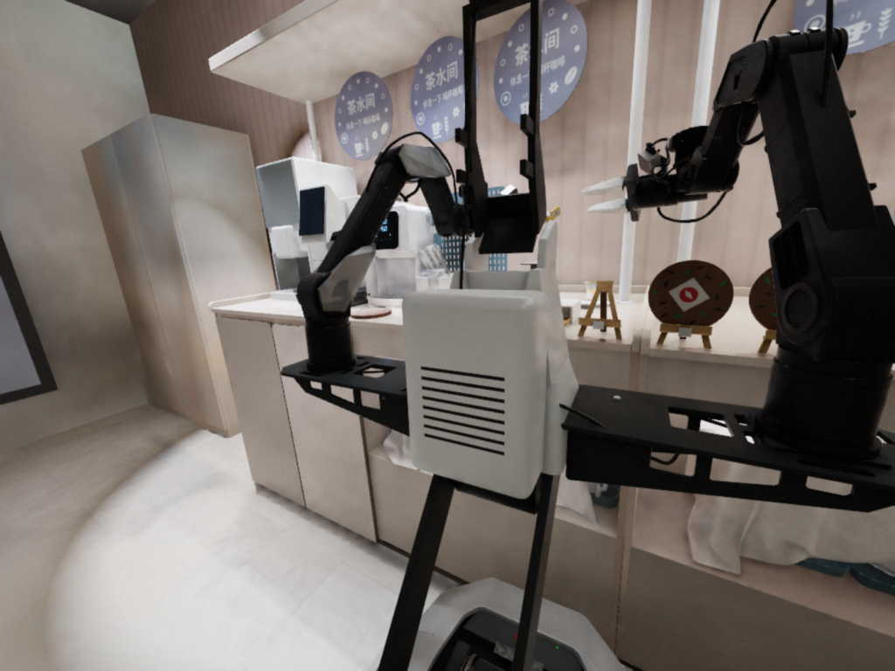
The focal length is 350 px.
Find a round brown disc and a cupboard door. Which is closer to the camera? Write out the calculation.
Round brown disc: at (693, 292), depth ≈ 67.8 cm
Cupboard door: at (274, 451), depth ≈ 157.2 cm
Comparison: 67.8 < 157.2
Closer: round brown disc
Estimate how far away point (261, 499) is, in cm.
164.5
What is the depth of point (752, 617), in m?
0.741
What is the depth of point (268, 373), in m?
1.435
